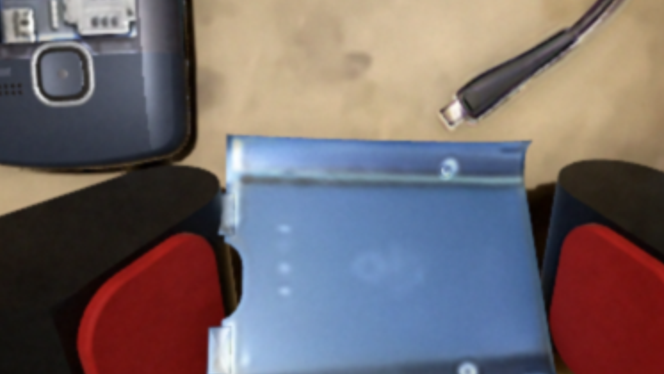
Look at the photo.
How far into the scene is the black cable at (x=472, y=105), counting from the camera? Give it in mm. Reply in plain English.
It's roughly 143 millimetres from the lens.
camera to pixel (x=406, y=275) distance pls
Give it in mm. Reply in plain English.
The depth is 115 millimetres.
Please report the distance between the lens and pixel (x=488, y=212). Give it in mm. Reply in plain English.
About 122 millimetres from the camera.
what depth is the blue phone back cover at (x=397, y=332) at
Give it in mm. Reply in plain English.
It's about 111 millimetres away.
